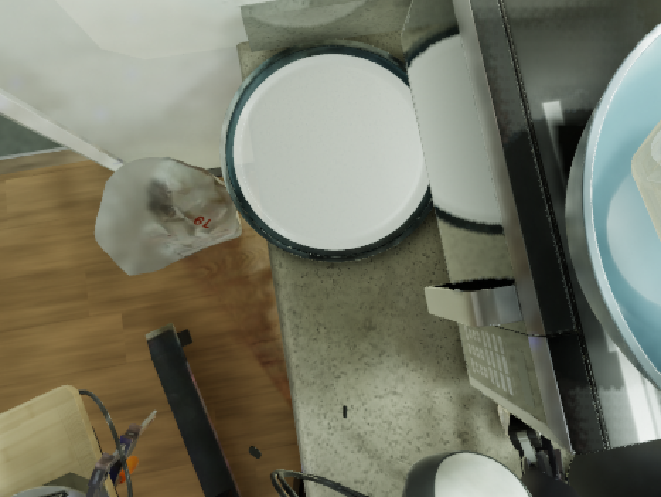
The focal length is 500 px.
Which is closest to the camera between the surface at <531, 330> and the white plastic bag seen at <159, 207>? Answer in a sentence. Depth-wise, of the surface at <531, 330> and the white plastic bag seen at <159, 207>, the nearer is the surface at <531, 330>.
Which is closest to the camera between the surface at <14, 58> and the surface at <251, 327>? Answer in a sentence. Depth-wise, of the surface at <14, 58> and the surface at <251, 327>, the nearer is the surface at <14, 58>.
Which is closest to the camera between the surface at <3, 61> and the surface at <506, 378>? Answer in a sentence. Depth-wise, of the surface at <3, 61> and the surface at <506, 378>, the nearer is the surface at <506, 378>.
